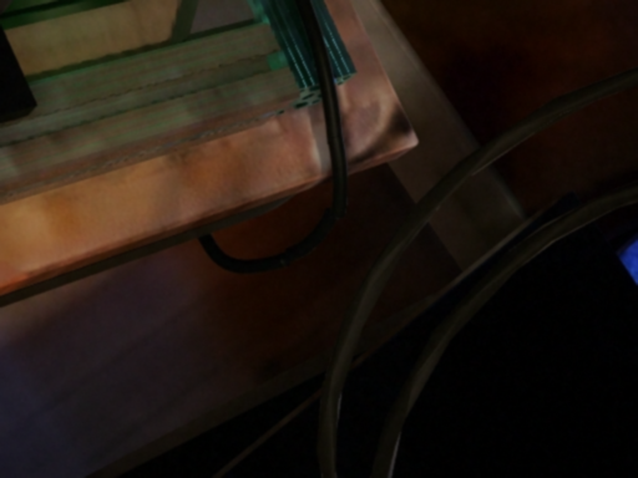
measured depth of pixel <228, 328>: 160 centimetres
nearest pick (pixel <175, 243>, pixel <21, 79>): pixel <21, 79>
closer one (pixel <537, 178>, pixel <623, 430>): pixel <623, 430>
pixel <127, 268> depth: 156 centimetres
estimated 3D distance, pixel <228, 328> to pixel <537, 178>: 35 centimetres
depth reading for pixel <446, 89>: 167 centimetres
